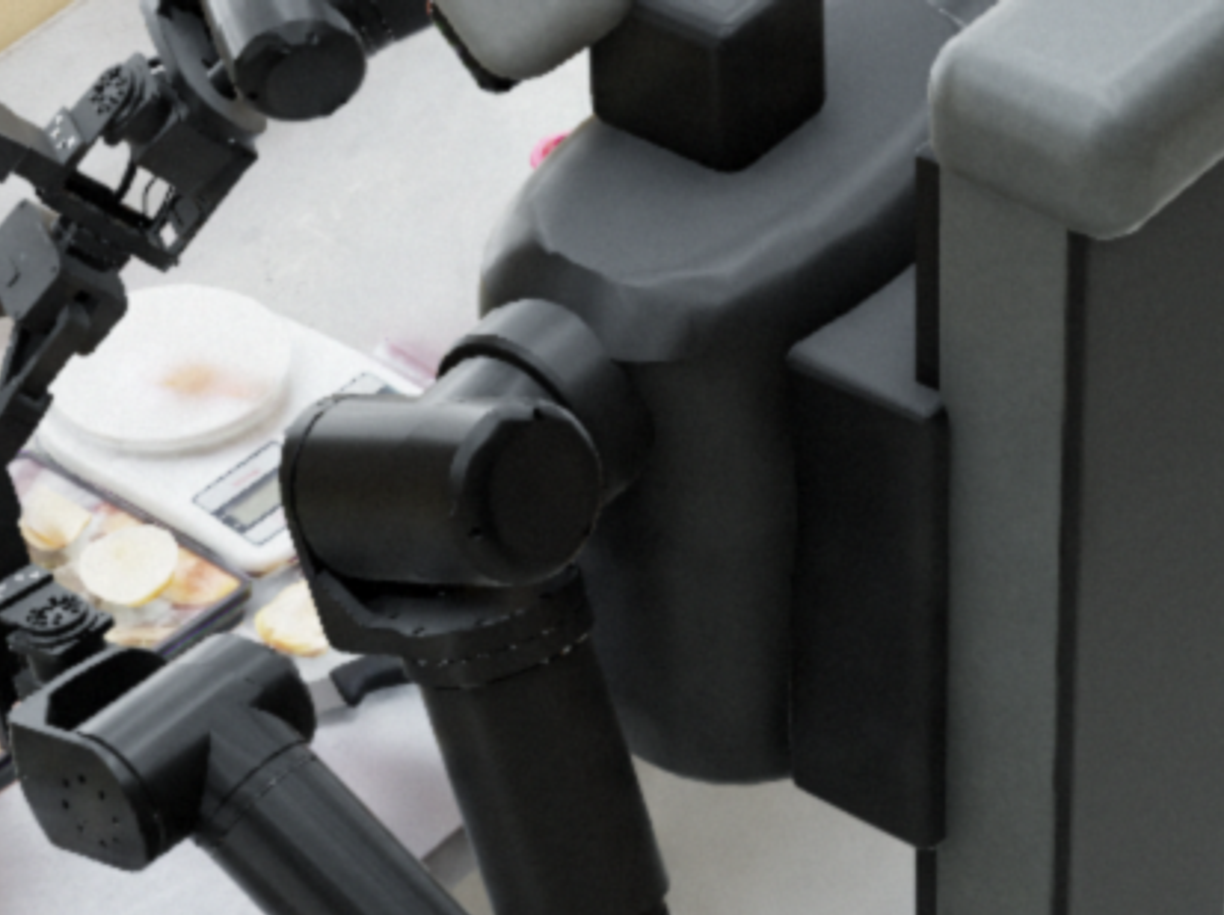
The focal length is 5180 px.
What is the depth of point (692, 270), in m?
2.38
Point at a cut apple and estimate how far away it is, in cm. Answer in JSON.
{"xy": [152, 561], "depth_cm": 301.9}
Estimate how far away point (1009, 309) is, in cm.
228.7
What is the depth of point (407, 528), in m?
2.35
